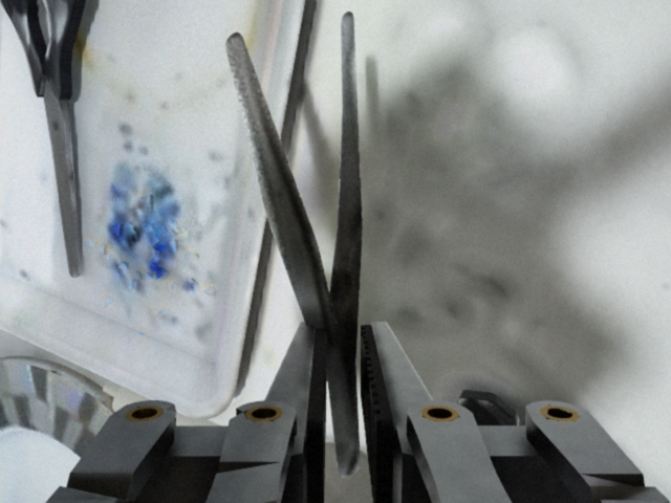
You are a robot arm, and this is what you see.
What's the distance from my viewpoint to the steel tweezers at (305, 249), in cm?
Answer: 15.9 cm
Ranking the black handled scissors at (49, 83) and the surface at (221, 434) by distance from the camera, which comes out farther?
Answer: The black handled scissors at (49, 83)
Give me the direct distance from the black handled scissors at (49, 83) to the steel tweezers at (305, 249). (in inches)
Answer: 6.9 in
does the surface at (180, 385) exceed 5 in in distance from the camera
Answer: Yes
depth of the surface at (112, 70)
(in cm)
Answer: 26.1 cm
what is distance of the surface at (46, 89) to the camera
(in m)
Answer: 0.269 m
